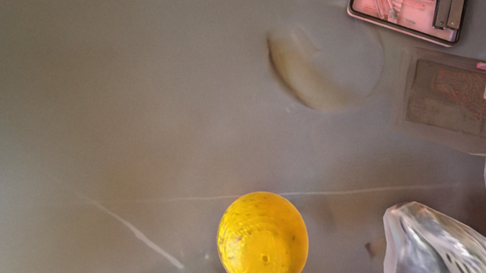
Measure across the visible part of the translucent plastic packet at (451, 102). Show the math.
True size ≈ 11.9 cm
Edges: (443, 144), (461, 56)
Size in pixels = √((461 − 443)² + (144 − 56)²) = 90 px
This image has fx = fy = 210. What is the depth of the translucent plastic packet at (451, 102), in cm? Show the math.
Distance = focal length × true size / size in pixels = 210 × 11.9 / 90 = 27.8 cm
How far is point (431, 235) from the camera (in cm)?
22.1
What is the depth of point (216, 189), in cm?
25.9
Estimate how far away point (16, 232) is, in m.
0.247
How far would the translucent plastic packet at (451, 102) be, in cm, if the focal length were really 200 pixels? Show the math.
Distance = focal length × true size / size in pixels = 200 × 11.9 / 90 = 26.4 cm
